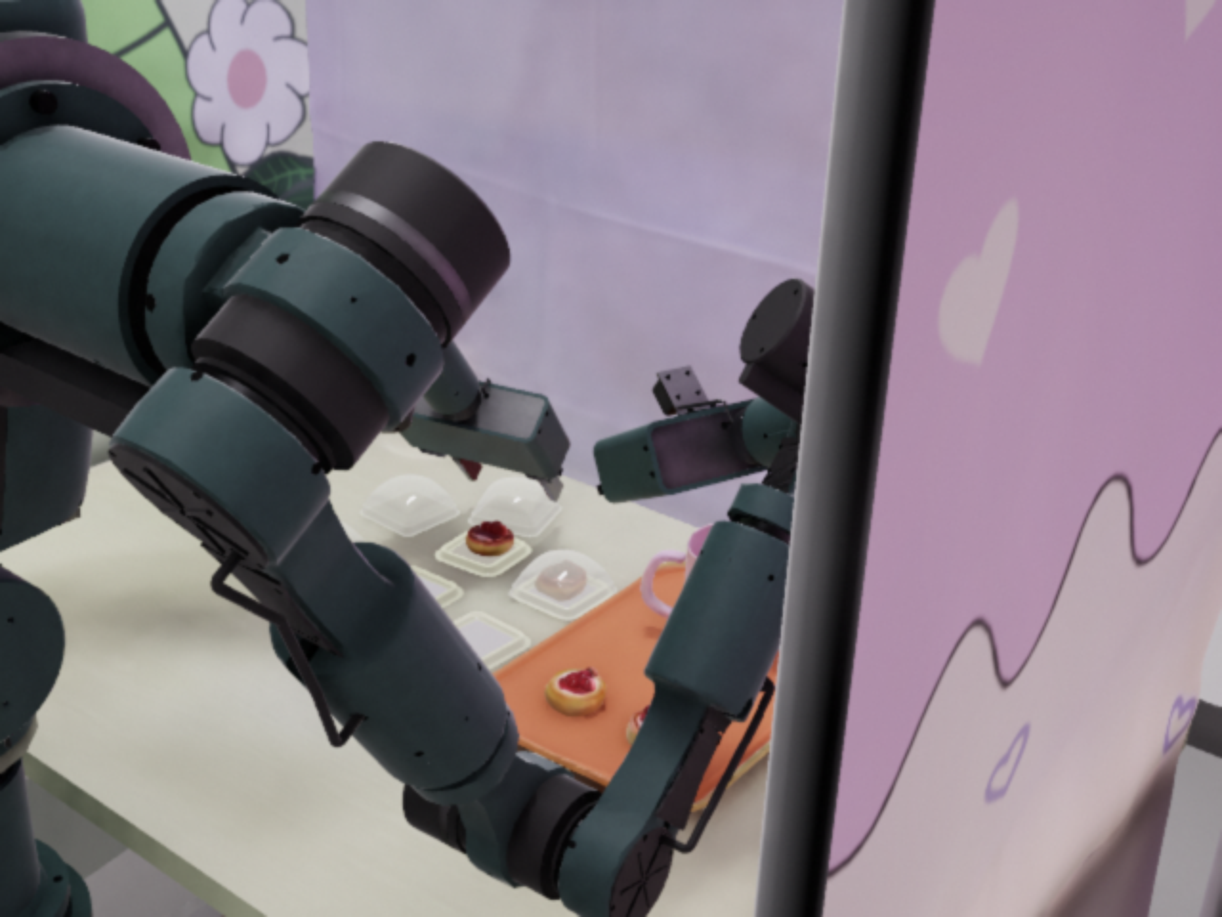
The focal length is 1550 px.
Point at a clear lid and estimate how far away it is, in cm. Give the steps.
Position in the image: (424, 501)
Edges: (372, 520), (442, 489)
Apparent size = √((442 − 372)² + (520 − 489)²) = 77 px
Actual size ≈ 7.1 cm
Distance = focal length × actual size / apparent size = 1550 × 7.1 / 77 = 142.9 cm
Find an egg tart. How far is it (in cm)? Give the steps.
Position in the image: (503, 537)
Edges: (465, 537), (513, 537)
Apparent size = 513 − 465 = 48 px
Actual size ≈ 4.3 cm
Distance = focal length × actual size / apparent size = 1550 × 4.3 / 48 = 138.9 cm
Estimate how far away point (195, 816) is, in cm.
105.0
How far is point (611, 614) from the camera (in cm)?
129.9
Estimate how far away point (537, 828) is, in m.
0.775
